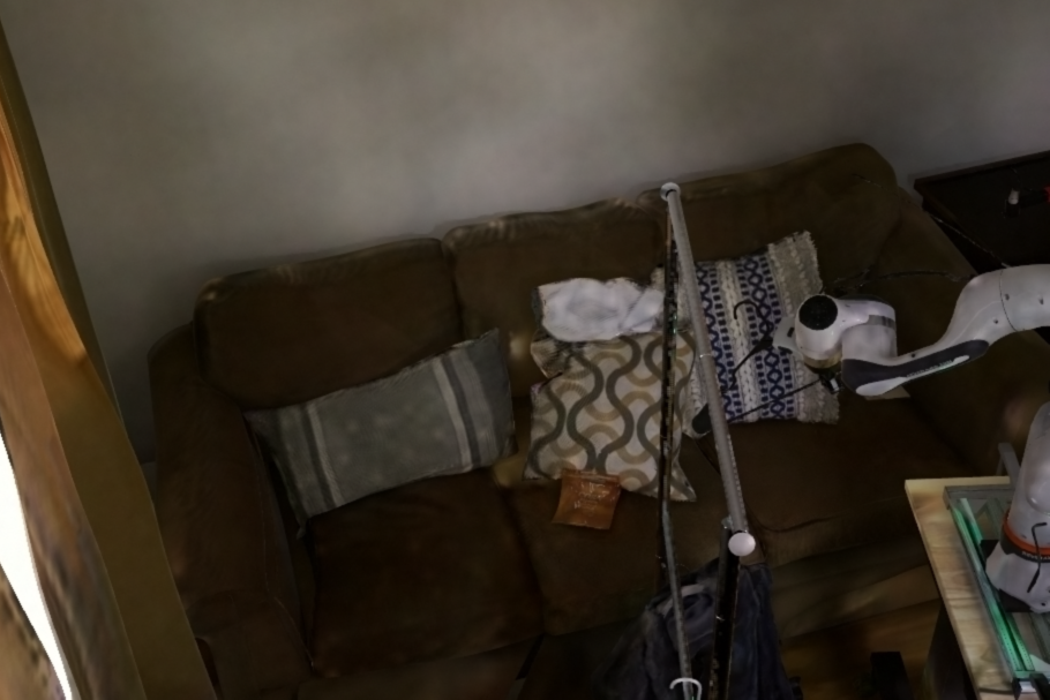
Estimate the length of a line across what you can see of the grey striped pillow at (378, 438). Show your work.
Real size ≈ 60.7 cm
Edge pixels: (279, 472), (510, 394)
Size in pixels = √((510 − 279)² + (472 − 394)²) = 244 px
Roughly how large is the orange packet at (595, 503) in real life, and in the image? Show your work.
Real size ≈ 13.5 cm
Edge pixels: (559, 499), (615, 506)
Size in pixels = √((615 − 559)² + (506 − 499)²) = 56 px
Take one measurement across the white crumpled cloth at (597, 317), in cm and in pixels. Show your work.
Real size ≈ 15.9 cm
Edge pixels: (596, 279), (598, 341)
Size in pixels = √((598 − 596)² + (341 − 279)²) = 62 px
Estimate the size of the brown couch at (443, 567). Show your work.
Real size ≈ 50.5 cm
Edge pixels: (315, 589), (526, 553)
Size in pixels = √((526 − 315)² + (589 − 553)²) = 214 px
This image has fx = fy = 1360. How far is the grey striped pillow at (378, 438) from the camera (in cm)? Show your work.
Distance = focal length × real size ÷ size in pixels = 1360 × 60.7 ÷ 244 = 338.3 cm
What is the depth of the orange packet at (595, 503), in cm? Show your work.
Distance = focal length × real size ÷ size in pixels = 1360 × 13.5 ÷ 56 = 327.9 cm
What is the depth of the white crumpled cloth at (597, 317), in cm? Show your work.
Distance = focal length × real size ÷ size in pixels = 1360 × 15.9 ÷ 62 = 348.8 cm
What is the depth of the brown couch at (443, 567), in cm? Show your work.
Distance = focal length × real size ÷ size in pixels = 1360 × 50.5 ÷ 214 = 320.9 cm
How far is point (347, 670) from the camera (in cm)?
313.7
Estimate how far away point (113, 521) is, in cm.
222.8
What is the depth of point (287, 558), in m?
3.294
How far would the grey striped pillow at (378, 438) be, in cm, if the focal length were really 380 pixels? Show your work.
Distance = focal length × real size ÷ size in pixels = 380 × 60.7 ÷ 244 = 94.5 cm
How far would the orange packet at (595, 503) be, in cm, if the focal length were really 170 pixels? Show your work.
Distance = focal length × real size ÷ size in pixels = 170 × 13.5 ÷ 56 = 41.0 cm
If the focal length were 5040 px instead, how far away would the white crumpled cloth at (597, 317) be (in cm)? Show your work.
Distance = focal length × real size ÷ size in pixels = 5040 × 15.9 ÷ 62 = 1292.5 cm
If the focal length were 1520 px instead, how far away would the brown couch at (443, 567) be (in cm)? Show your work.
Distance = focal length × real size ÷ size in pixels = 1520 × 50.5 ÷ 214 = 358.7 cm
